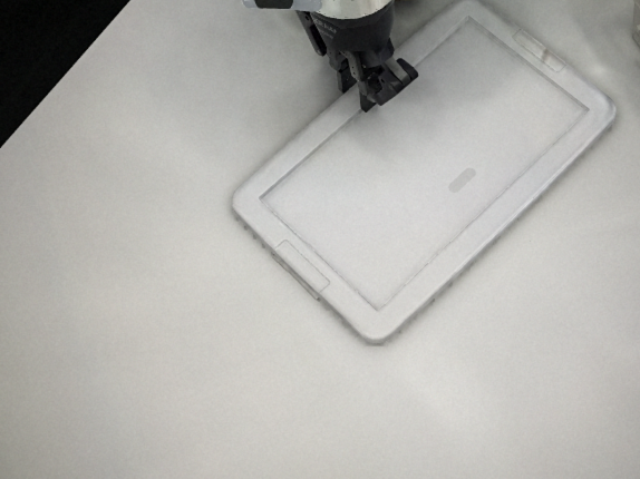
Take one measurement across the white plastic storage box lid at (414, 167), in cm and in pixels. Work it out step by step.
Real size ≈ 34.0 cm
Edge pixels: (295, 280), (545, 46)
Size in pixels = √((545 - 295)² + (280 - 46)²) = 342 px
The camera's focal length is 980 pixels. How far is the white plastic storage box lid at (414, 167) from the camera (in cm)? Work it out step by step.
Depth = focal length · real size / size in pixels = 980 · 34.0 / 342 = 97.4 cm
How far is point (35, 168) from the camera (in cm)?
95.9
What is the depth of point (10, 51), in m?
1.887
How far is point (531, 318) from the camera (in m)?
0.872
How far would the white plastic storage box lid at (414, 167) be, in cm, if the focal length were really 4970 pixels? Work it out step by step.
Depth = focal length · real size / size in pixels = 4970 · 34.0 / 342 = 494.1 cm
